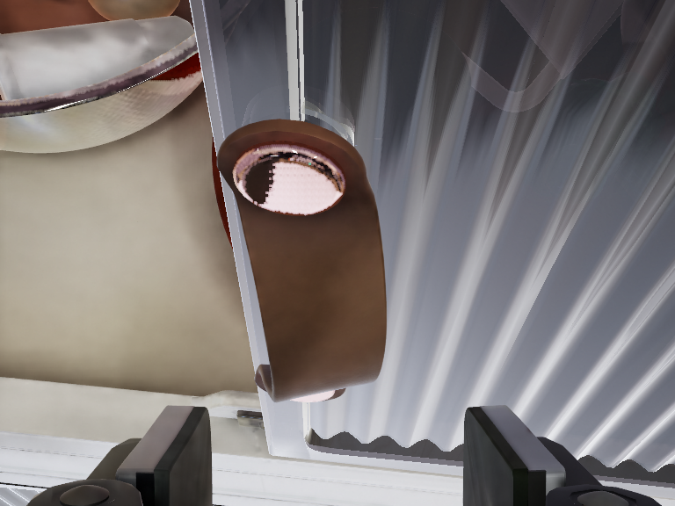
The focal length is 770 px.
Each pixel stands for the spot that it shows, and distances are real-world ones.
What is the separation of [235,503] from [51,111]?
0.148m

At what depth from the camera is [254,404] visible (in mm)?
225

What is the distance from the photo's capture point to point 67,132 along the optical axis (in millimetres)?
279

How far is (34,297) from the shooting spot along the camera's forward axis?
296 mm

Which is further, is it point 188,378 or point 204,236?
point 204,236

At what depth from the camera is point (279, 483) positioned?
249 millimetres

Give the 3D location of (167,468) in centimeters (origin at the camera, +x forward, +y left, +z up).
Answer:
(9.5, 2.1, -2.6)

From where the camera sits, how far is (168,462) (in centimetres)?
9.7

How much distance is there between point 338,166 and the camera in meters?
0.102

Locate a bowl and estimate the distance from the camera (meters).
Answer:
(38, 127), 0.270 meters

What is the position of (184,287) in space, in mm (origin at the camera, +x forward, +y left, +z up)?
(299, 59, -13)

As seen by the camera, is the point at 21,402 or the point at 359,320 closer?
the point at 359,320

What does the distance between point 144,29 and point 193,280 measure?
3.85 inches

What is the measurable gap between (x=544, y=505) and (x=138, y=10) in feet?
0.912

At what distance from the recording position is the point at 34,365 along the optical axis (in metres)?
0.281

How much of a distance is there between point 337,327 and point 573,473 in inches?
1.58

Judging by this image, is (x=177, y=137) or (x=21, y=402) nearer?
(x=21, y=402)

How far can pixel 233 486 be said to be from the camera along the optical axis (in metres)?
0.257
